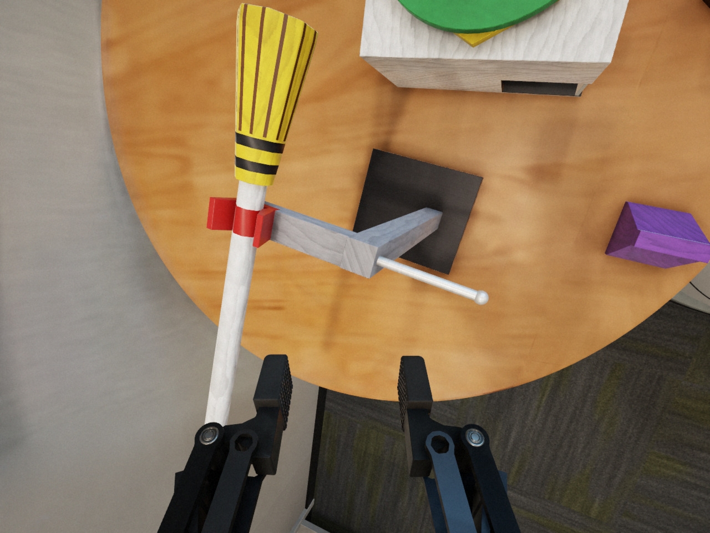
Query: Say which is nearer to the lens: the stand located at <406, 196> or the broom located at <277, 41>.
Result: the broom
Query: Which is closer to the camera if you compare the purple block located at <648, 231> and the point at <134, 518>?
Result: the purple block located at <648, 231>
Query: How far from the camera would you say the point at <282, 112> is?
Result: ~13.9 cm
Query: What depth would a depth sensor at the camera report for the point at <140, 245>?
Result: ~51.5 cm
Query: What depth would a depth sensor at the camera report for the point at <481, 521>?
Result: ~8.6 cm
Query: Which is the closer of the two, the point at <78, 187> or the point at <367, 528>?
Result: the point at <78, 187>
